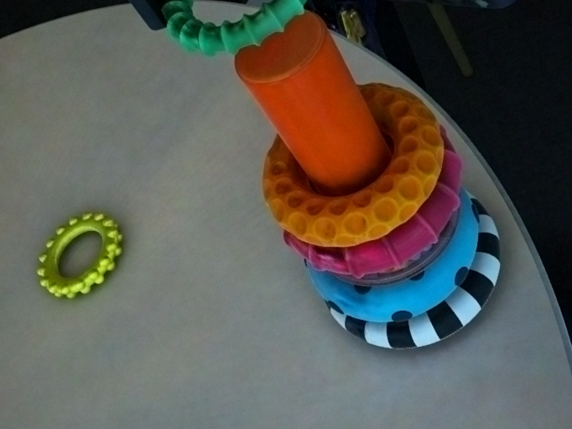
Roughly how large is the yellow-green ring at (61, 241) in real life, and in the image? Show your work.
Actual size: about 6.6 cm
Edge pixels: (49, 291), (110, 218)
Apparent size = sqrt((110 - 49)^2 + (291 - 218)^2) = 95 px
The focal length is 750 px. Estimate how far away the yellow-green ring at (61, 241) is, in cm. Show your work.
Distance = focal length * actual size / apparent size = 750 * 6.6 / 95 = 52.1 cm
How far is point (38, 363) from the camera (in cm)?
51.4
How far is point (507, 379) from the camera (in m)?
0.388
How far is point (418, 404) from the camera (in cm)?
39.8
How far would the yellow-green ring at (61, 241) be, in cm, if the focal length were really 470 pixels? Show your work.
Distance = focal length * actual size / apparent size = 470 * 6.6 / 95 = 32.7 cm
